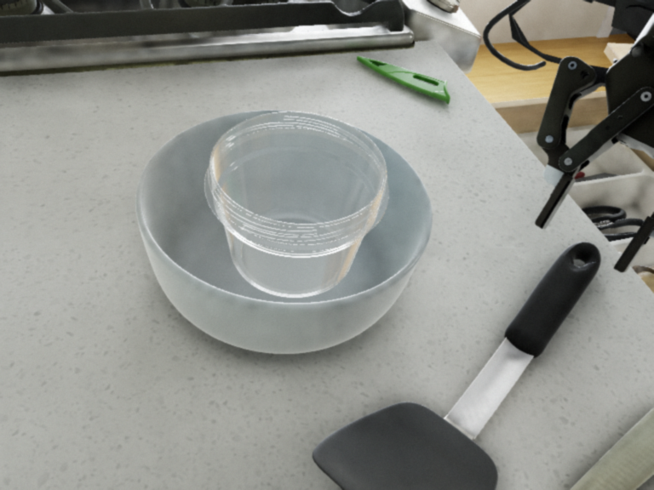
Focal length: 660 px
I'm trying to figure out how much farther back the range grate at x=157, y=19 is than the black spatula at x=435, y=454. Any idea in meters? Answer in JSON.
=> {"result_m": 0.25}
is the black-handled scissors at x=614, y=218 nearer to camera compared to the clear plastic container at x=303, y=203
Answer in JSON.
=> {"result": false}
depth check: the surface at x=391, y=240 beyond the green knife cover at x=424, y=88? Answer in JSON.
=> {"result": false}
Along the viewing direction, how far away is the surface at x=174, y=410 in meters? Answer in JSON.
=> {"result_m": 0.36}
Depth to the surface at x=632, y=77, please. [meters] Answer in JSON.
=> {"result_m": 0.40}
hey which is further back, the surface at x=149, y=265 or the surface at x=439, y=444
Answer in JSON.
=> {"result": "surface at x=149, y=265"}
